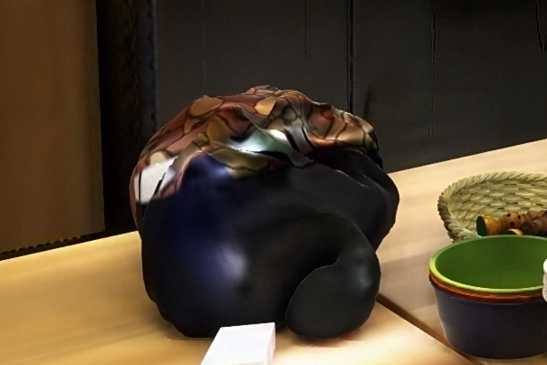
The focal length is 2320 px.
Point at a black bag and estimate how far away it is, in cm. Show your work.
Location: (224, 181)
Opposite edges: (131, 210), (396, 213)
Apparent size = √((396 − 131)² + (213 − 210)²) = 265 px
Actual size ≈ 24.8 cm
Depth = focal length × actual size / apparent size = 2320 × 24.8 / 265 = 217.1 cm
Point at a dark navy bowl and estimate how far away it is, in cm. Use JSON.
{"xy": [498, 337], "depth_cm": 195.4}
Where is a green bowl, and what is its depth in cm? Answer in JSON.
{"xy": [505, 259], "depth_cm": 204.5}
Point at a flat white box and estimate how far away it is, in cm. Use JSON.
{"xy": [233, 362], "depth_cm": 192.9}
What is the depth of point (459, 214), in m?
2.22
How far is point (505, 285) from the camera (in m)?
2.05
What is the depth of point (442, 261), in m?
2.01
